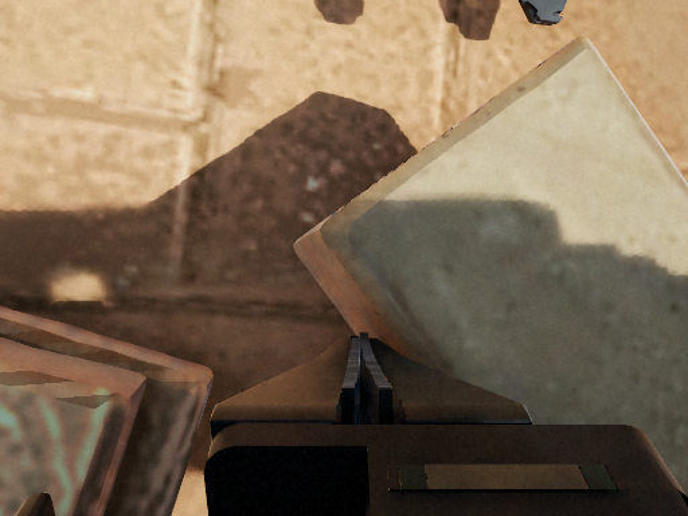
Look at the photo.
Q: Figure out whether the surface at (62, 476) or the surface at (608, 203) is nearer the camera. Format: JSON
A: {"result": "surface at (62, 476)"}
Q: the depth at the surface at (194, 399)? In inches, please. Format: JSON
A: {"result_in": 8}
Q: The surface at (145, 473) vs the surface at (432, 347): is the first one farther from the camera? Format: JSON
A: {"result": true}
